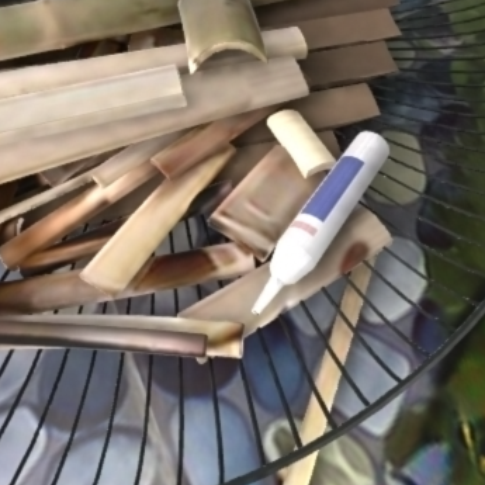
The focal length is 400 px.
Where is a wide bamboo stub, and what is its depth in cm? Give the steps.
Position in the image: (217, 3)
Endpoints: (183, 29), (255, 16)
Apparent span = sqrt((255 - 183)^2 + (29 - 16)^2) = 73 px
True span ≈ 3.8 cm
Distance = focal length * true span / apparent span = 400 * 3.8 / 73 = 20.8 cm
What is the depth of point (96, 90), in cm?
18.4
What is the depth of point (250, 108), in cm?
19.9
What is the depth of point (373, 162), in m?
0.182
